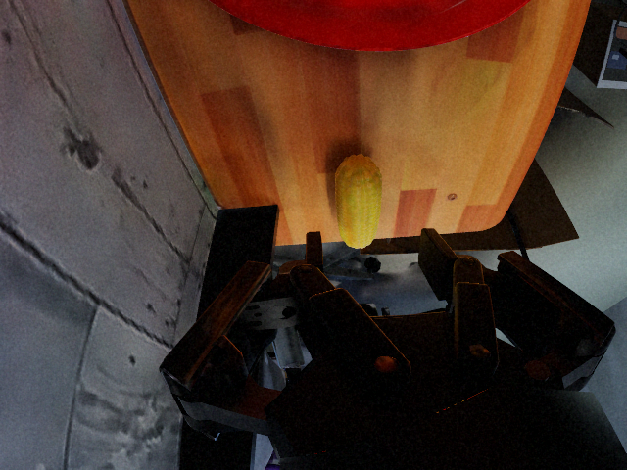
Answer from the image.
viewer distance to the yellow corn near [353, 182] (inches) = 7.4
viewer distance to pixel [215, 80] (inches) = 6.2
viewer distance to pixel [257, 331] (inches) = 4.8
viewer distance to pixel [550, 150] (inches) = 35.0
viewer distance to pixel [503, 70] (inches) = 5.8
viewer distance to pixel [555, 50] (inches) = 5.0
